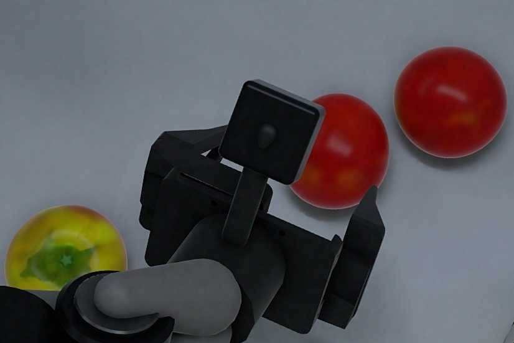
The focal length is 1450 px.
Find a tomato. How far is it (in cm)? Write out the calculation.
Location: (467, 89)
Endpoints: (410, 61), (490, 141)
Apparent size = sqrt((490 - 410)^2 + (141 - 61)^2) = 113 px
True size ≈ 7.3 cm
Distance from the camera = focal length * true size / apparent size = 1450 * 7.3 / 113 = 93.7 cm
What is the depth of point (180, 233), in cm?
79.4
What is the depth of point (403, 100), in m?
0.927
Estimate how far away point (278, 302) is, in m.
0.797
